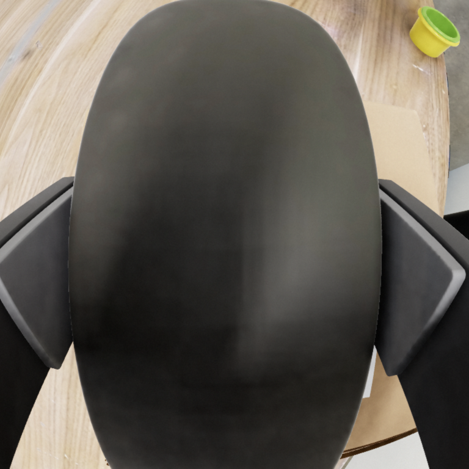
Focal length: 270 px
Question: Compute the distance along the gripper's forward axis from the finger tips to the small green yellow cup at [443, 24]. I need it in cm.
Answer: 19.8 cm

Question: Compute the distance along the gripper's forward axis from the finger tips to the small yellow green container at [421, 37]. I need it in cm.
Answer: 19.8 cm

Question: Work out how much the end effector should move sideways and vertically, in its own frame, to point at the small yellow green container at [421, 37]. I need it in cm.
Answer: right: 19.8 cm / up: 11.9 cm

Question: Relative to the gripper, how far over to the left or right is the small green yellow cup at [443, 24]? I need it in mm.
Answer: right: 232 mm

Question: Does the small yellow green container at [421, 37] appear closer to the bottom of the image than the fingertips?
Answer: no

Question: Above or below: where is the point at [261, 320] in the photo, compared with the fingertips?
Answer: below

